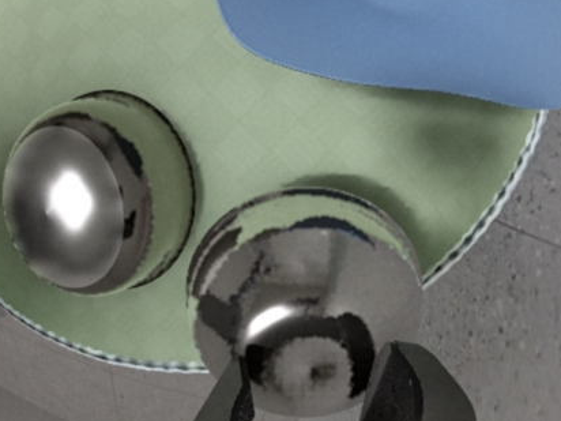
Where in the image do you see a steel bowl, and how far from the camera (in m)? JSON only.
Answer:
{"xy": [311, 269], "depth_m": 0.109}

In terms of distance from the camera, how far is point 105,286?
5.74 inches

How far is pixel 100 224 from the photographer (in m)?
0.131

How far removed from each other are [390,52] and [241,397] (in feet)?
0.466

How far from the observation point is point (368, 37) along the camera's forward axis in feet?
0.420

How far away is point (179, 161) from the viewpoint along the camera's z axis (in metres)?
0.169

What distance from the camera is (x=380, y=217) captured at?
0.140 metres

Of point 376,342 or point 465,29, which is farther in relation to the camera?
point 465,29

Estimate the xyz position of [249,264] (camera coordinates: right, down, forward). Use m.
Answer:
(-0.011, 0.020, 0.115)

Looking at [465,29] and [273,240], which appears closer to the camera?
[273,240]

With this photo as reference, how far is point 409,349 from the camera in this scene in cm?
8.0

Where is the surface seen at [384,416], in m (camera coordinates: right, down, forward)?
(0.034, 0.066, 0.086)

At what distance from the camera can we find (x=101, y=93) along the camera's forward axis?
0.165 metres

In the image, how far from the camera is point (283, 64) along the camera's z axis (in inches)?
4.06

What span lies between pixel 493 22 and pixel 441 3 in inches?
1.36

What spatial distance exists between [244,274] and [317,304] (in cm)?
2.9

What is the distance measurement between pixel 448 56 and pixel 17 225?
0.231m
